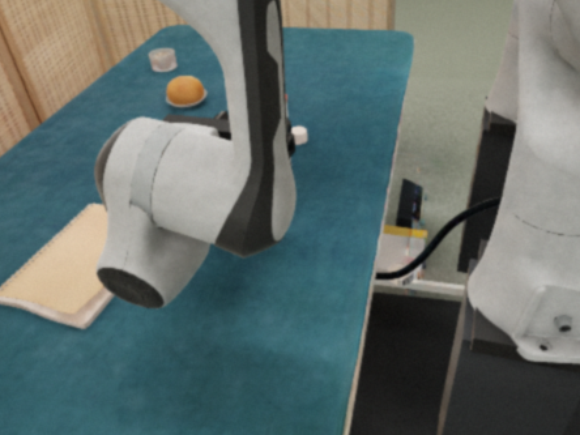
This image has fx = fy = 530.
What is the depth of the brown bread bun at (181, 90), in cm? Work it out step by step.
Real size ≈ 7.3 cm
Endpoints: (167, 90), (203, 90)
Apparent size = 203 - 167 = 36 px
Depth = focal length × real size / apparent size = 530 × 7.3 / 36 = 107.5 cm
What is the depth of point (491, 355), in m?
0.602
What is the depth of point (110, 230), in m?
0.478
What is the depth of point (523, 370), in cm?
60.1
